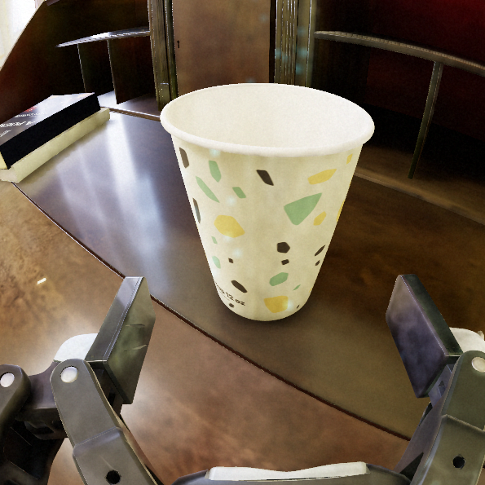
### Tell me the along-axis distance from the gripper's tips to the cream book near (81,129). Answer in cm. A rough figure will do. Format: JSON
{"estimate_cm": 32}

### In a straight line, how far is the black thick book near (6,141) from the fingertips (cm)? A rough figure will do. Format: JSON
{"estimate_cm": 36}

### For the cream book near (81,129), what's the left/right correction for the gripper (cm)? A rough figure will do. Format: JSON Positive means right.
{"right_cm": -26}

### distance gripper fingertips→the surface at (253,102) (cm)? A rough figure will do. Format: JSON
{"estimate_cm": 10}

### The gripper must shift which way to line up with the surface at (181,103), left or right? Format: JSON
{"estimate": "left"}

